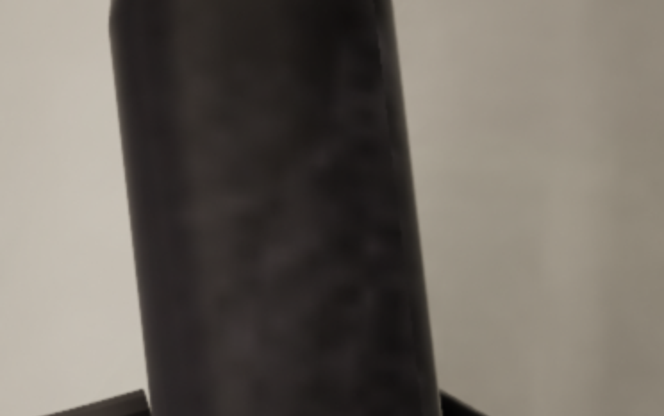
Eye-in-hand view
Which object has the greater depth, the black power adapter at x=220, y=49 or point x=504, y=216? point x=504, y=216
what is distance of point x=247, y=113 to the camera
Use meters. 0.093 meters
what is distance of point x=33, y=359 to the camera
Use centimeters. 27.1 centimeters
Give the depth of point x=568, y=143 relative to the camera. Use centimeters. 29.2 centimeters
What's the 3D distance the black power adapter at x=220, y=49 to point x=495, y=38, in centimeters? 21.9 centimeters
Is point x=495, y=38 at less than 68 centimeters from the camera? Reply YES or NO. YES
